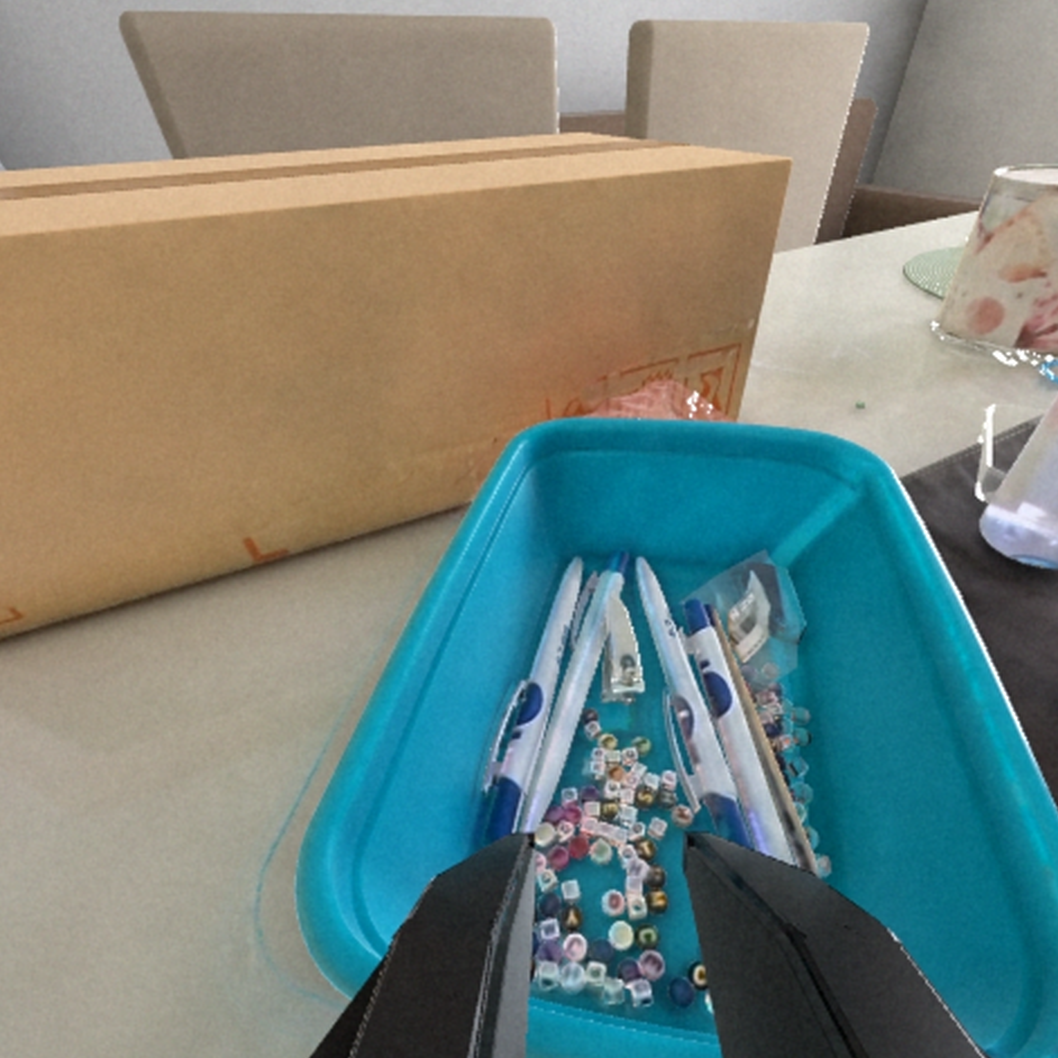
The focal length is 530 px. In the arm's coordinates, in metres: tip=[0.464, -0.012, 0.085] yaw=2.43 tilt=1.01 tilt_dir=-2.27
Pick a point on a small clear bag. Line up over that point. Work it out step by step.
Small clear bag: pixel (762, 650)
Where the gripper would land: (594, 995)
Gap right in the image ≈ 0.071 m
Gap up in the image ≈ 0.110 m
Image right, in the arm's axes = (cos(yaw), sin(yaw)) = (cos(2.43), sin(2.43)) = (-0.757, 0.653)
Image up, in the arm's axes = (-sin(yaw), cos(yaw)) = (-0.653, -0.757)
Move = gap right * image right + gap up * image up = 0.071 * (-0.757, 0.653) + 0.110 * (-0.653, -0.757) = (-0.126, -0.037) m
Target = tip + move = (0.464, -0.012) + (-0.126, -0.037) = (0.338, -0.049) m
Distance to move = sqrt((-0.126)^2 + (-0.037)^2) = 0.131 m
Lined up before moving (within 0.02 m)? 0.131 >= 0.02, so no
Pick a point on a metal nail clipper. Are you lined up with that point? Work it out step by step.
Metal nail clipper: pixel (618, 670)
Where the gripper would land: (594, 995)
Gap right in the image ≈ 0.014 m
Gap up in the image ≈ 0.098 m
Image right, in the arm's axes = (cos(yaw), sin(yaw)) = (cos(2.43), sin(2.43)) = (-0.757, 0.653)
Image up, in the arm's axes = (-sin(yaw), cos(yaw)) = (-0.653, -0.757)
Move = gap right * image right + gap up * image up = 0.014 * (-0.757, 0.653) + 0.098 * (-0.653, -0.757) = (-0.075, -0.065) m
Target = tip + move = (0.464, -0.012) + (-0.075, -0.065) = (0.389, -0.077) m
Distance to move = sqrt((-0.075)^2 + (-0.065)^2) = 0.099 m
Lined up (within 0.02 m)? 0.099 >= 0.02, so no
